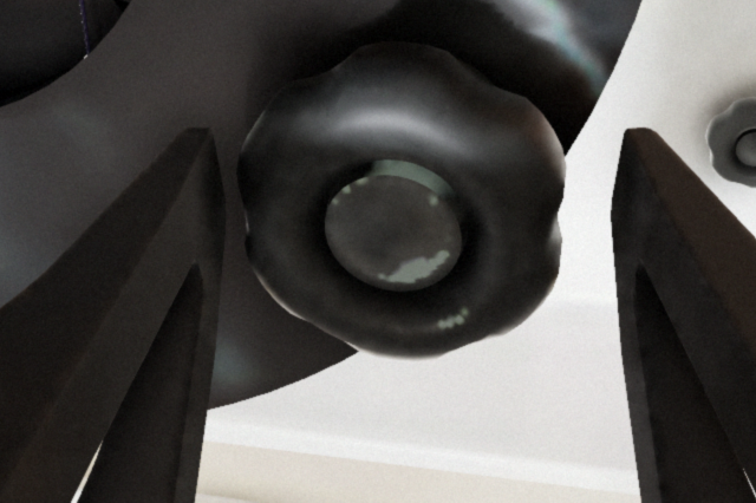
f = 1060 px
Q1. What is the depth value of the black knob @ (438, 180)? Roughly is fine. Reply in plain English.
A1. Along the camera's viewing axis, the black knob @ (438, 180) is 11 centimeters out.

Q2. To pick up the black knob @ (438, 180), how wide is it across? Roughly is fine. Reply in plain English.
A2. In reality, the black knob @ (438, 180) is 3 centimeters wide.

